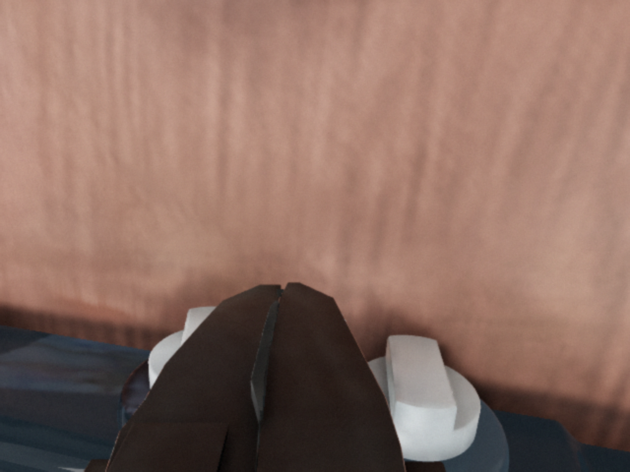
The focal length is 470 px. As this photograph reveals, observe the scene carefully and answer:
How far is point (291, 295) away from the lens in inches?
3.14

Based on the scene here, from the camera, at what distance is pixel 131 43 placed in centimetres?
11.1

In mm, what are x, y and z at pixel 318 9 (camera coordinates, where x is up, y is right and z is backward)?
(48, 1, -99)

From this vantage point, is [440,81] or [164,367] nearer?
[164,367]

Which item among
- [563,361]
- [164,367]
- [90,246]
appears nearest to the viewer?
[164,367]

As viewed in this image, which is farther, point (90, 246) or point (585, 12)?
point (90, 246)

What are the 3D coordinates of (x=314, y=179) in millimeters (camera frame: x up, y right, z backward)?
(13, 0, -111)

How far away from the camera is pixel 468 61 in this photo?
0.096 m

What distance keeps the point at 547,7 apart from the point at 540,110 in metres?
0.019

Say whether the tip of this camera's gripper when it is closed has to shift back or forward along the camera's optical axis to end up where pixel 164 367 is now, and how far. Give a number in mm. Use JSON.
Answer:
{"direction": "back", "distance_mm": 29}

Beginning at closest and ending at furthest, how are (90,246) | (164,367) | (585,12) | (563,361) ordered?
(164,367)
(585,12)
(563,361)
(90,246)

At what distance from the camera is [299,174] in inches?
4.38

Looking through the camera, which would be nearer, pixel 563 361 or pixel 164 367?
pixel 164 367

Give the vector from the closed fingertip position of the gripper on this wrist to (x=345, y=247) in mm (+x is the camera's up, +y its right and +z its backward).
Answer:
(18, 13, -24)

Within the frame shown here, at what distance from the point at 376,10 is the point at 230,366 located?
0.076 metres

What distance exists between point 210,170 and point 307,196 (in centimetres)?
2.5

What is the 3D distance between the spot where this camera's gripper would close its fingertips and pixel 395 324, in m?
0.038

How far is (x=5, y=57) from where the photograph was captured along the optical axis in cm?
11.9

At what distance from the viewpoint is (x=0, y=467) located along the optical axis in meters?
0.104

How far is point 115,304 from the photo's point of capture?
13.5cm

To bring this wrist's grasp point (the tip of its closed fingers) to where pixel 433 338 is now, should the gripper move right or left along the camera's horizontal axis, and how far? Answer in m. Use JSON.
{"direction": "right", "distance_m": 0.035}

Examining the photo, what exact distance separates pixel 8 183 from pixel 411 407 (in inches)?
4.75

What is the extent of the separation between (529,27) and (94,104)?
0.328 feet

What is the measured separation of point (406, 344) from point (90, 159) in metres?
0.092

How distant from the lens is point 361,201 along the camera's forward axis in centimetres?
11.0

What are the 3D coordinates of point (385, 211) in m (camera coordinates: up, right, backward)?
(0.006, 0.016, -0.110)

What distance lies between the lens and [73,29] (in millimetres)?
113
